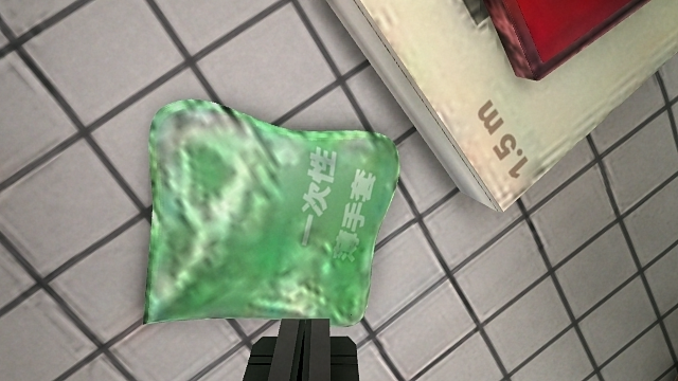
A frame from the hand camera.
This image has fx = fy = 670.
### Depth check: which is nearer the camera, the cardboard box at <345, 11> or pixel <371, 352>?
cardboard box at <345, 11>

### how far away is the green plastic packet at <319, 197> from the camera in this shot
(Unit: inches) Just the number.
10.8

### How far is pixel <385, 36> from where the picture was taken? (Unit: inches) Just the number.
9.5

### how far is pixel <122, 312> from the cardboard box at <345, 11> in real life
(Unit: inches) Just the number.
5.9

